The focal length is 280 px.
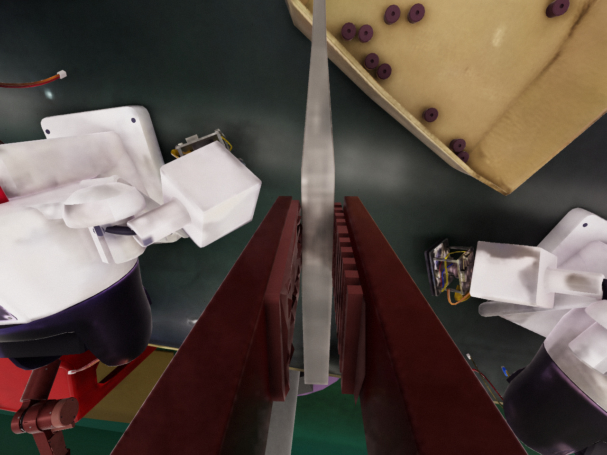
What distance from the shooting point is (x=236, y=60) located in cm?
26.9

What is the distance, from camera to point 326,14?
0.249m

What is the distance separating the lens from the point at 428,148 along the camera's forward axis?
29.2 cm

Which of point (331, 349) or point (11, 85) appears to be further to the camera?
point (331, 349)

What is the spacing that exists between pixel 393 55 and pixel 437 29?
0.135ft

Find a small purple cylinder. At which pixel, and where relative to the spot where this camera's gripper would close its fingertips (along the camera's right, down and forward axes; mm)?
(558, 5), offset (208, -186, 151)

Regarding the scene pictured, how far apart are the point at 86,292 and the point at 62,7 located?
0.267 meters

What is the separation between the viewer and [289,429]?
703mm

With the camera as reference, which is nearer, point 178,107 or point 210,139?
point 210,139

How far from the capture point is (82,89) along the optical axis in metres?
0.286

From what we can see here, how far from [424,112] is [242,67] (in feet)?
0.600

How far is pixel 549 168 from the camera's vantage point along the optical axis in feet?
0.963

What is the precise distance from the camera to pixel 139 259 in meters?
0.363

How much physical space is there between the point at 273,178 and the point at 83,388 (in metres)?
1.141

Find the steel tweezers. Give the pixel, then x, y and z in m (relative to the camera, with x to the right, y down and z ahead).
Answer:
[317,146], at (0.003, -0.019, 0.067)

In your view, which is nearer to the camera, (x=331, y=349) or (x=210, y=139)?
(x=210, y=139)

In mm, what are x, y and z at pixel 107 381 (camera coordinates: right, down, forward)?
(-754, 591, 1070)

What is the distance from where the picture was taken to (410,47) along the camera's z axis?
256 millimetres

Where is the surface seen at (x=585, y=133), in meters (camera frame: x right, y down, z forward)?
(0.283, -0.094, 0.279)
